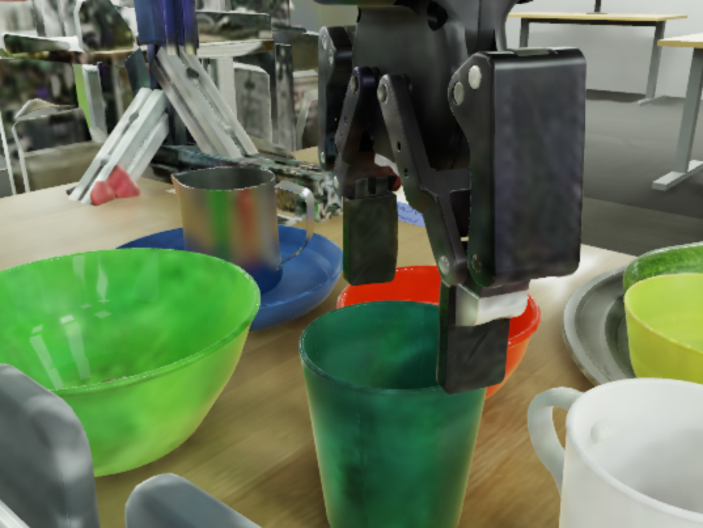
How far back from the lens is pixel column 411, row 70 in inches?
Approximately 8.4 inches.
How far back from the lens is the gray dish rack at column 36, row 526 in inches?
Approximately 6.1 inches.
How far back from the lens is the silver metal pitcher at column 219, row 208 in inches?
Approximately 18.6 inches.
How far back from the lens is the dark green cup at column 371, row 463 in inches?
Approximately 9.9 inches.
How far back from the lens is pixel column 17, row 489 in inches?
Approximately 6.1 inches.
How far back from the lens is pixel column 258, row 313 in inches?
Approximately 17.7 inches.
